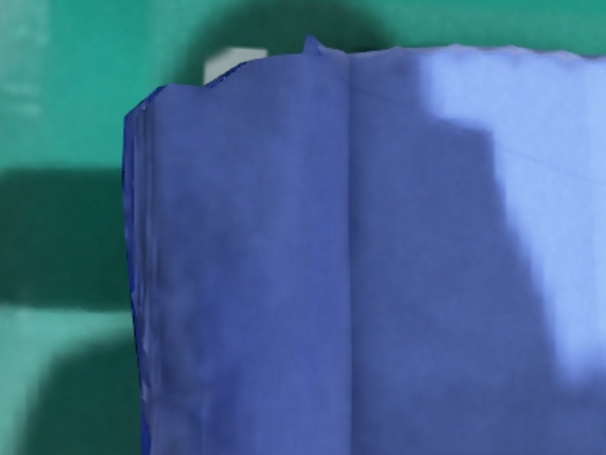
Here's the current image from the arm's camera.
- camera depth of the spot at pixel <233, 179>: 4.8 inches
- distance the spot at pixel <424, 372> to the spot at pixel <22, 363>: 6.1 inches
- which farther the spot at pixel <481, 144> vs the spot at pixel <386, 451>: The spot at pixel <481, 144>
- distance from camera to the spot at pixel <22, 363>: 7.4 inches
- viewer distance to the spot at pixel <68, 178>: 7.9 inches
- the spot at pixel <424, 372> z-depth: 8.0 inches
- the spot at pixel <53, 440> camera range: 7.3 inches
